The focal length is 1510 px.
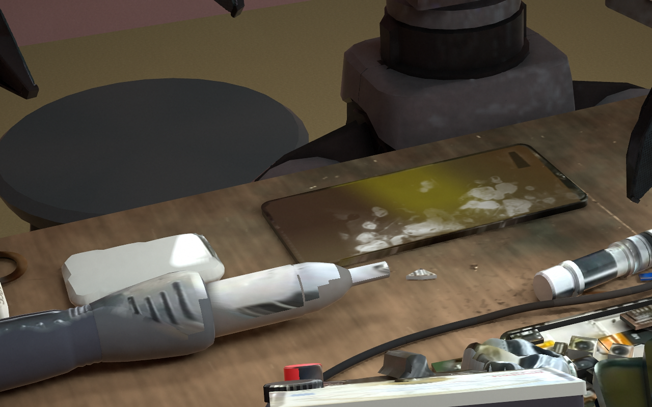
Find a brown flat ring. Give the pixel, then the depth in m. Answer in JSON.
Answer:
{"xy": [10, 277], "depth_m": 0.718}

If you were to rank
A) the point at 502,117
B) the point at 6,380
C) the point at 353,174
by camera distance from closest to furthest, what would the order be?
the point at 6,380 → the point at 353,174 → the point at 502,117

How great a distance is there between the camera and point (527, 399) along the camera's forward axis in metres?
0.463

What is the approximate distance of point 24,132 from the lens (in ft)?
5.011

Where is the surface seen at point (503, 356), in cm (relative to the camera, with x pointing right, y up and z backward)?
(7.0, -6.0, -59.3)

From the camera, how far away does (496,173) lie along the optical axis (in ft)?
2.581

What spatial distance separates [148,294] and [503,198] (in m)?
0.210

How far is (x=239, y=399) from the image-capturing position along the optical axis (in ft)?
2.065

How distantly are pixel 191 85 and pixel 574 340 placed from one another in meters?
1.022

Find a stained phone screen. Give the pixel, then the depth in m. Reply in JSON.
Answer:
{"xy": [359, 236], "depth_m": 0.735}

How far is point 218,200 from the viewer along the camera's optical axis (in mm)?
781

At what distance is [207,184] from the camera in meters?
1.412

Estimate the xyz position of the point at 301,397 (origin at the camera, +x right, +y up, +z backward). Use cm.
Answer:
(-0.8, -6.3, -48.9)

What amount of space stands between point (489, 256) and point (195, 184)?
722 millimetres

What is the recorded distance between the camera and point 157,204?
780mm

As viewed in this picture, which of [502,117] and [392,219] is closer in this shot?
[392,219]

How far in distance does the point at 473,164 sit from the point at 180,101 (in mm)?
817

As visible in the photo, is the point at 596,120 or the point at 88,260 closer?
the point at 88,260

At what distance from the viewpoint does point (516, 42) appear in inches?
37.00
